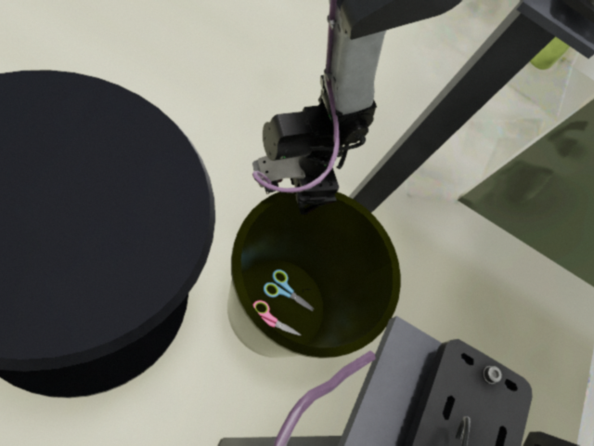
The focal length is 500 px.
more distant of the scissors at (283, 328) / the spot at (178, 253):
the scissors at (283, 328)
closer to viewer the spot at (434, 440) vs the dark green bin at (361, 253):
the spot at (434, 440)
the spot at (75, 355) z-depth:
56.9 cm
